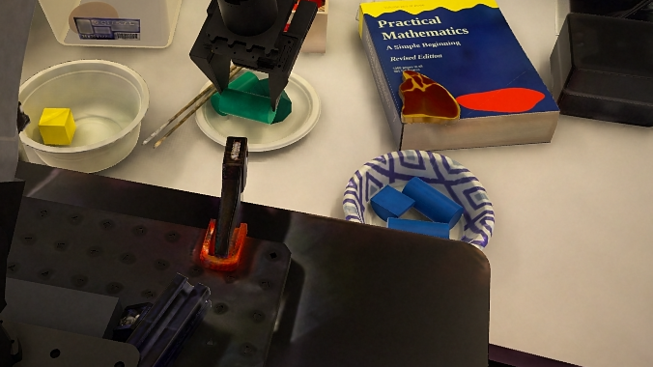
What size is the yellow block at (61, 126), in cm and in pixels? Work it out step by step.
True size ≈ 4.5 cm
Endpoints: (38, 126), (76, 126)
Apparent size = 76 − 38 = 38 px
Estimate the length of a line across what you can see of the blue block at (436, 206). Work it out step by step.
True size ≈ 6.5 cm
Endpoints: (404, 185), (457, 221)
Apparent size = √((457 − 404)² + (221 − 185)²) = 64 px
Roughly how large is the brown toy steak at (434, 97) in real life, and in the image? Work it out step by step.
True size ≈ 6.1 cm
Endpoints: (400, 96), (454, 99)
Apparent size = √((454 − 400)² + (99 − 96)²) = 54 px
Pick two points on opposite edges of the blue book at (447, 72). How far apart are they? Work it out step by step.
True size ≈ 19.1 cm
Endpoints: (374, 78), (533, 67)
Apparent size = √((533 − 374)² + (78 − 67)²) = 159 px
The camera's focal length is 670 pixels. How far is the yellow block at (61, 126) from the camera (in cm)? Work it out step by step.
Depth = focal length × true size ÷ apparent size = 670 × 4.5 ÷ 38 = 79.3 cm
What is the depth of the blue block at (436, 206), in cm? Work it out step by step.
Depth = focal length × true size ÷ apparent size = 670 × 6.5 ÷ 64 = 68.0 cm
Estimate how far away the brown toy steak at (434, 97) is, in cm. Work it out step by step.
Depth = focal length × true size ÷ apparent size = 670 × 6.1 ÷ 54 = 75.7 cm
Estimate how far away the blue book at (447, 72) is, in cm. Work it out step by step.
Depth = focal length × true size ÷ apparent size = 670 × 19.1 ÷ 159 = 80.5 cm
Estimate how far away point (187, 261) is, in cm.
47.8
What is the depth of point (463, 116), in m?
0.749
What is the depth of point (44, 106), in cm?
78.1
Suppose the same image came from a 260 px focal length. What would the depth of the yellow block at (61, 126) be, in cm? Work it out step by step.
Depth = focal length × true size ÷ apparent size = 260 × 4.5 ÷ 38 = 30.8 cm
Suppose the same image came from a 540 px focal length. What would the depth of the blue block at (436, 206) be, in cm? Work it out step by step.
Depth = focal length × true size ÷ apparent size = 540 × 6.5 ÷ 64 = 54.8 cm
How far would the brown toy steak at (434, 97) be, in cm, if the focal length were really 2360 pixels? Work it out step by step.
Depth = focal length × true size ÷ apparent size = 2360 × 6.1 ÷ 54 = 266.6 cm
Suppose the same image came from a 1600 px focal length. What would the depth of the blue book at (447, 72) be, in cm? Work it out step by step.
Depth = focal length × true size ÷ apparent size = 1600 × 19.1 ÷ 159 = 192.2 cm
